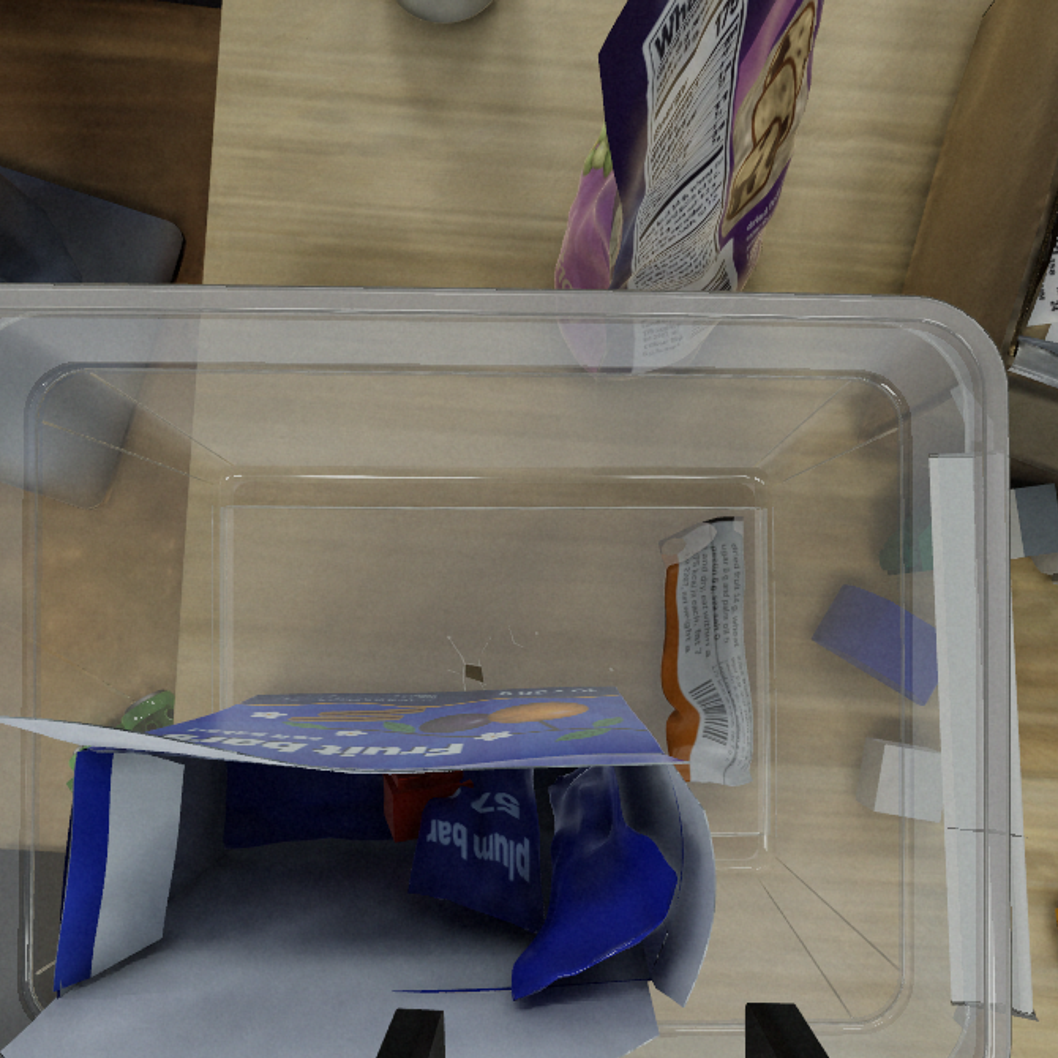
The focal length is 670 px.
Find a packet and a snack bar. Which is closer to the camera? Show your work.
Packet: at (468, 837), depth ≈ 24.9 cm
Snack bar: at (709, 583), depth ≈ 33.1 cm
Depths: 24.9 < 33.1
Closer: packet
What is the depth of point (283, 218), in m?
0.34
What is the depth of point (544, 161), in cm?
34.1
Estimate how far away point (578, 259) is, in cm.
28.5
